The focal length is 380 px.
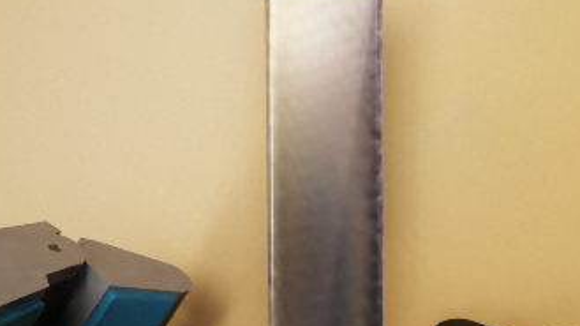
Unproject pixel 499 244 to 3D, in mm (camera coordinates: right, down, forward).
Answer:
(75, 28, 126)

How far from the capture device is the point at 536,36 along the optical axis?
0.376 feet

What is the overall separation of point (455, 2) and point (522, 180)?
0.067 m

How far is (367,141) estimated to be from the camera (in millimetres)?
104

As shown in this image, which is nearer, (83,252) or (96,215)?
(83,252)

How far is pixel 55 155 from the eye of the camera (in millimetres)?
156

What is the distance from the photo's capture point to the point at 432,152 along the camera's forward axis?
0.127m

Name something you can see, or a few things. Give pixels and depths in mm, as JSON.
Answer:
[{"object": "metal bar weight", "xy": [314, 22], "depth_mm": 103}]

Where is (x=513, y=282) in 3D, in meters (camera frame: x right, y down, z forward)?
(0.080, 0.042, 0.126)

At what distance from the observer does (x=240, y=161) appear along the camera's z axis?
0.142 metres

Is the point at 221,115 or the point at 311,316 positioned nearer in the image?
the point at 311,316

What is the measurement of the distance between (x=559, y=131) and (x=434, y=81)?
4.6cm

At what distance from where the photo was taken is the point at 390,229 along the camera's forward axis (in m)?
0.133

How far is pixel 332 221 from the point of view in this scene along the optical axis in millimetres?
109

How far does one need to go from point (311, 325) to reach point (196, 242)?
56 mm

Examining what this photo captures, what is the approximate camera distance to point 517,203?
12.3 centimetres

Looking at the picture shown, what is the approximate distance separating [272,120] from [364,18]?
0.127 feet
